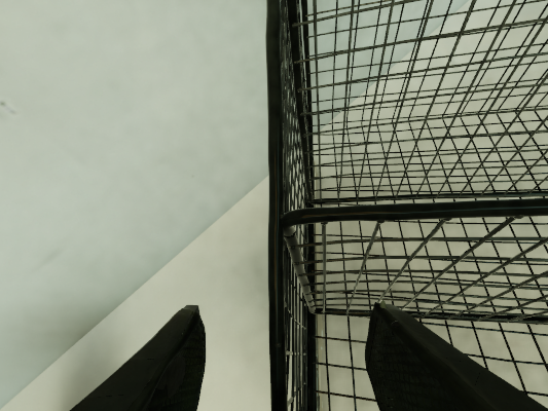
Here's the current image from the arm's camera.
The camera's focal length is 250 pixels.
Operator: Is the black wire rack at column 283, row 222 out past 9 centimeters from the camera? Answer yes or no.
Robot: no
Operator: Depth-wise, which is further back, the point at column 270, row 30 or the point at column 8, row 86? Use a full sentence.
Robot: Comparing the point at column 270, row 30 with the point at column 8, row 86, the object at greater depth is the point at column 8, row 86.
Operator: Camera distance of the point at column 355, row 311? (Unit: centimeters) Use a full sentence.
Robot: In this image, the depth of the point at column 355, row 311 is roughly 14.0 centimeters.
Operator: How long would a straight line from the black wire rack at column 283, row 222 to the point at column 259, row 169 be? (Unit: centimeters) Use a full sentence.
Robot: The segment joining the black wire rack at column 283, row 222 and the point at column 259, row 169 has a length of 19.8 centimeters.
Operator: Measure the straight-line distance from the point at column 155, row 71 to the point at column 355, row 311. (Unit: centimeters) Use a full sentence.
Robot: The actual distance between the point at column 155, row 71 and the point at column 355, row 311 is close to 17.5 centimeters.
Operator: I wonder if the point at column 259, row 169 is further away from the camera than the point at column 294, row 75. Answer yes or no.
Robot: yes
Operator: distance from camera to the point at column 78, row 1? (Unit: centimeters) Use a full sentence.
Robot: Measured from the camera, the point at column 78, row 1 is 10.2 centimeters away.
